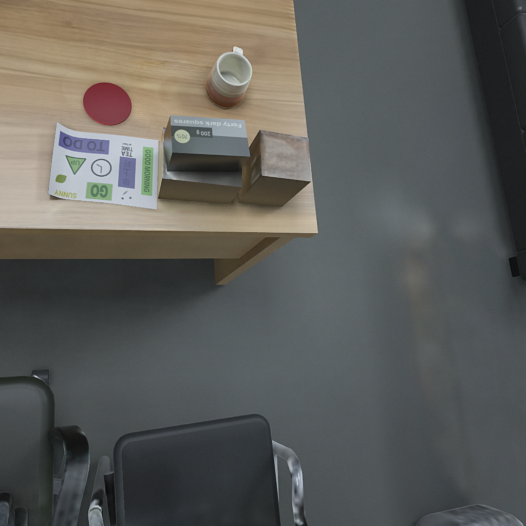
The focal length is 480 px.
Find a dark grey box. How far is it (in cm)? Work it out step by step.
Position in the image: (219, 153)
Edges: (163, 143), (248, 144)
Size in pixels = √((248 − 163)² + (144 − 143)²) = 85 px
Actual size ≈ 14.3 cm
Distance = focal length × actual size / size in pixels = 480 × 14.3 / 85 = 80.8 cm
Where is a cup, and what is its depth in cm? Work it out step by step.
Position in the image: (234, 69)
Edges: (216, 104), (242, 52)
Size in pixels = √((242 − 216)² + (104 − 52)²) = 58 px
Actual size ≈ 11.2 cm
Distance = focal length × actual size / size in pixels = 480 × 11.2 / 58 = 92.7 cm
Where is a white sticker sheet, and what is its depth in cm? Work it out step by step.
Position in the image: (104, 166)
Edges: (51, 159), (157, 172)
Size in pixels = √((157 − 51)² + (172 − 159)²) = 107 px
Actual size ≈ 18.6 cm
Distance = focal length × actual size / size in pixels = 480 × 18.6 / 107 = 83.4 cm
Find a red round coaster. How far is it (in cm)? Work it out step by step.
Position in the image: (116, 110)
Edges: (83, 103), (131, 103)
Size in pixels = 131 − 83 = 48 px
Actual size ≈ 8.8 cm
Distance = focal length × actual size / size in pixels = 480 × 8.8 / 48 = 88.0 cm
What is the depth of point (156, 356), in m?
1.57
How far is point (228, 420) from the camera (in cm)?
126.2
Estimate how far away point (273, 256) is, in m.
1.78
